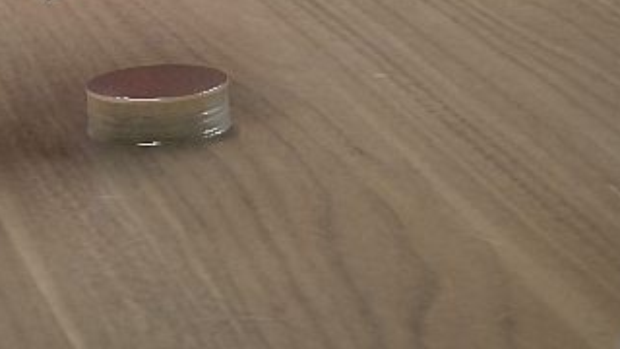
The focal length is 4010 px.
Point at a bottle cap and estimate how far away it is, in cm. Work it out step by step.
Position in the image: (134, 92)
Opposite edges: (89, 104), (228, 104)
Apparent span = 228 - 89 = 139 px
Physical span ≈ 3.6 cm
Distance = focal length · physical span / apparent span = 4010 · 3.6 / 139 = 103.9 cm
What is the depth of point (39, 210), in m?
0.990
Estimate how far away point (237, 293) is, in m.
0.913
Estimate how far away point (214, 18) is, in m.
1.183
